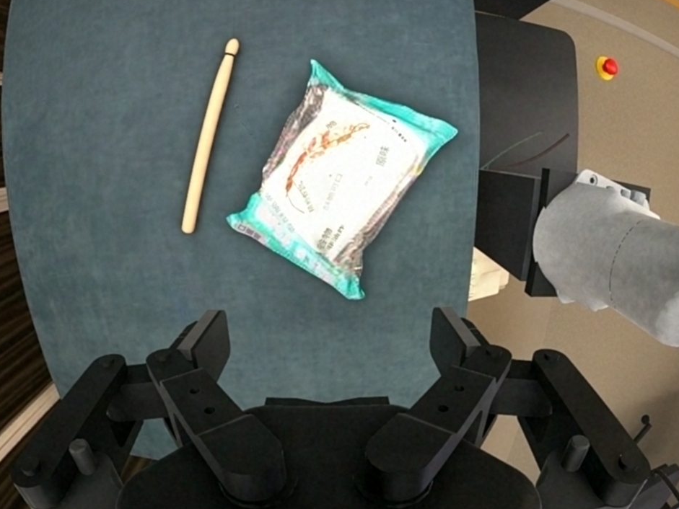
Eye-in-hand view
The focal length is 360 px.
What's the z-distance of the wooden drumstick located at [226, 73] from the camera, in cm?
about 36.4 centimetres
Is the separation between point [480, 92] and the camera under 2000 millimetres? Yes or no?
yes
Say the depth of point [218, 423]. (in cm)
about 6.5 centimetres
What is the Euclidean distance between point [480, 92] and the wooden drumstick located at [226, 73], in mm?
about 796 millimetres
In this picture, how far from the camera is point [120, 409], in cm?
about 9.1 centimetres
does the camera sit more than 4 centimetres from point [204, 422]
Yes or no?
yes
